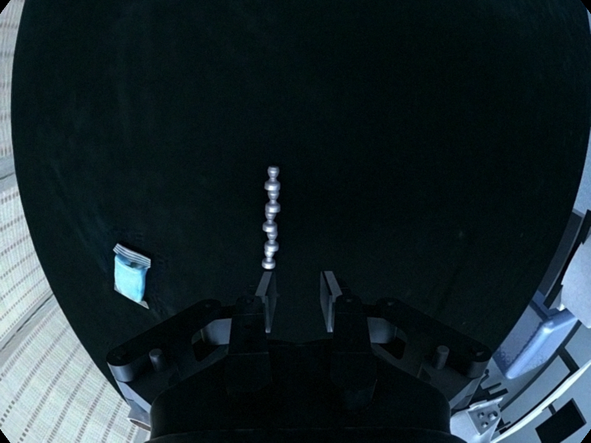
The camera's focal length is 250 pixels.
From the lens, point (347, 354) is about 6.1 cm away.
Of point (421, 371) and point (330, 300), the camera is closer to point (421, 371).
The camera sees point (327, 361) at a depth of 6.9 cm.
Seen from the camera, point (434, 376) lies at a depth of 6.2 cm.
The segment joining point (434, 376) and point (347, 354) has a length of 3.5 cm.
In camera coordinates, point (333, 348) has a depth of 6.8 cm.
In camera coordinates, point (441, 348) has a depth of 6.7 cm.
